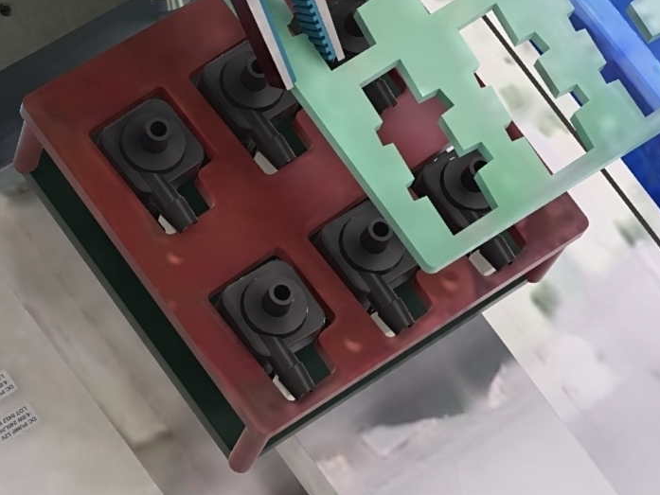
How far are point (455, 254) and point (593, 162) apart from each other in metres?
0.084

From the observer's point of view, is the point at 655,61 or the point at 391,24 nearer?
the point at 391,24

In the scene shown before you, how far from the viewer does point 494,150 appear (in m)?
1.293

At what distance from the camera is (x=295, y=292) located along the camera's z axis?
130.0cm

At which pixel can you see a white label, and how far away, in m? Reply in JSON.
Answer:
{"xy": [11, 423], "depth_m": 1.384}

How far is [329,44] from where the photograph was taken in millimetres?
1286

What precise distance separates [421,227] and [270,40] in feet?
0.357

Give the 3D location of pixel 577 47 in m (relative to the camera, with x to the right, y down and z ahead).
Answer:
(0.116, -0.094, 1.322)

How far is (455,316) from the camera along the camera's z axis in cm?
133.2

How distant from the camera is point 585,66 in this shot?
1319 mm

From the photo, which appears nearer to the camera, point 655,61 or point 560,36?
point 560,36

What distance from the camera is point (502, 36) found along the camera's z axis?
1.538 meters

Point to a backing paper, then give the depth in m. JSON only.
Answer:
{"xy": [6, 492], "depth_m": 1.372}

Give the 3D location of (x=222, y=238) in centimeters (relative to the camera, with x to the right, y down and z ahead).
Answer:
(-5.0, -0.4, 131.4)

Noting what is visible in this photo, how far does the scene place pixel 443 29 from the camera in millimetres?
1311

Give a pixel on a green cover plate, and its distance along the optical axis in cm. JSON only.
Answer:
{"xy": [505, 188], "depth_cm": 128.6}

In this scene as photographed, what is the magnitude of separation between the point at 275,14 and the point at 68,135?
113 millimetres

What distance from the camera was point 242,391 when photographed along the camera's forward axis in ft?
4.222

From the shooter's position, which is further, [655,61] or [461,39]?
[655,61]

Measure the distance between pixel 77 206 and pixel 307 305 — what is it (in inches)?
5.56
